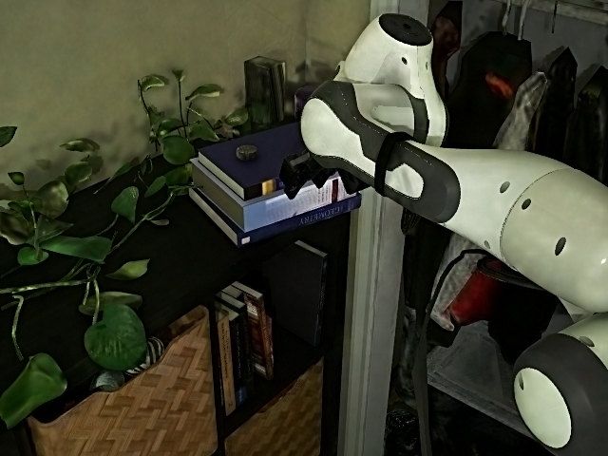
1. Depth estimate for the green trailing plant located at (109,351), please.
100.9 cm.
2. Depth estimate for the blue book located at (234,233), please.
121.5 cm.
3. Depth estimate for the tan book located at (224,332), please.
128.0 cm.
